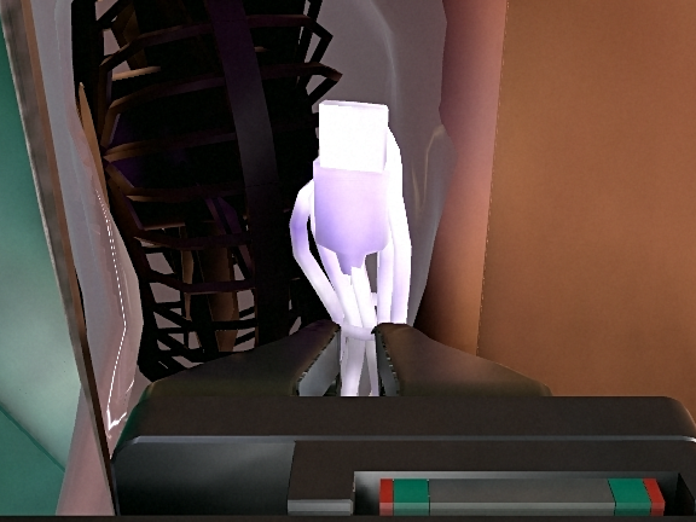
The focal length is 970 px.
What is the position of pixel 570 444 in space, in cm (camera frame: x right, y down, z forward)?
(2.5, 2.0, 10.6)

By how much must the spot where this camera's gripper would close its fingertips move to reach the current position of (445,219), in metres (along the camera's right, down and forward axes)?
(0.021, -0.027, 0.040)

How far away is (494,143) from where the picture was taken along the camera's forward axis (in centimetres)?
20.3

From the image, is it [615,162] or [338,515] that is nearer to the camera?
[338,515]

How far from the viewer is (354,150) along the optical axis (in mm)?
167

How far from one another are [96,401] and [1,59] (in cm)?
23.3

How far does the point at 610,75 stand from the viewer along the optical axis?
6.44 inches

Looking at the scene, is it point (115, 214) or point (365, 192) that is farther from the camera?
point (115, 214)

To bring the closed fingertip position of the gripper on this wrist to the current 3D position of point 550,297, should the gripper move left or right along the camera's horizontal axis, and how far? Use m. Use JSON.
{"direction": "right", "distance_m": 0.039}

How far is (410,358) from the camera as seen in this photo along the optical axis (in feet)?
0.46

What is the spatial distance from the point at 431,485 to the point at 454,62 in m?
0.13

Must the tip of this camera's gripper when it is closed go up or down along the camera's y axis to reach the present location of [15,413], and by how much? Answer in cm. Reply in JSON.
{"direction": "down", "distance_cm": 5.7}

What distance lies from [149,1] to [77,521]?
21.1 cm

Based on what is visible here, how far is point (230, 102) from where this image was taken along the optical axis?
21.7cm

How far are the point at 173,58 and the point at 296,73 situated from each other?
1.94 inches

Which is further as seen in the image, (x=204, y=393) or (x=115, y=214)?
(x=115, y=214)

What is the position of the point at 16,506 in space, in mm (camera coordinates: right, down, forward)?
(-168, 125, 500)

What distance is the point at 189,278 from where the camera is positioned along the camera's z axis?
322 mm

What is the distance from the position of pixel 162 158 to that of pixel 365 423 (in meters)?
0.17

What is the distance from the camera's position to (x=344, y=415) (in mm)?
113

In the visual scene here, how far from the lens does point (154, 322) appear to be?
0.819 feet

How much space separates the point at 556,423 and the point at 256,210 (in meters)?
0.12

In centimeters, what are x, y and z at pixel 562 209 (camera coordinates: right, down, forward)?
(4.1, -1.0, 18.6)

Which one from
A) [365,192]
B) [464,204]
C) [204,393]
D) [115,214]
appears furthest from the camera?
[115,214]

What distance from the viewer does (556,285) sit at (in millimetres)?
195

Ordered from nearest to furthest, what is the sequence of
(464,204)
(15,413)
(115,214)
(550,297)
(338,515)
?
(338,515) → (550,297) → (464,204) → (115,214) → (15,413)

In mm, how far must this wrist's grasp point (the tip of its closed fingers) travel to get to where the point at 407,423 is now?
86
